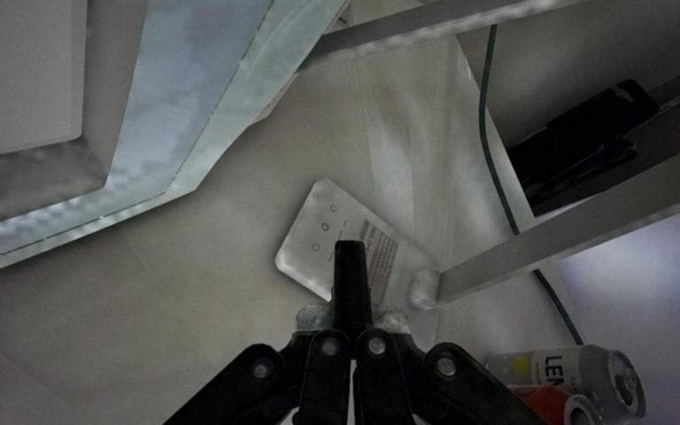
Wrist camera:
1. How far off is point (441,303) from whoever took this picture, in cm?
about 31.0cm
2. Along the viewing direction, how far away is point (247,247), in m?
about 0.276m
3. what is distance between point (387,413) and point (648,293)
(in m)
about 1.162m
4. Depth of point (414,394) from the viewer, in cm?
about 9.4cm
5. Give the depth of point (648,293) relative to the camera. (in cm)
about 91.0cm
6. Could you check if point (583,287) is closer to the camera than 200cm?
yep
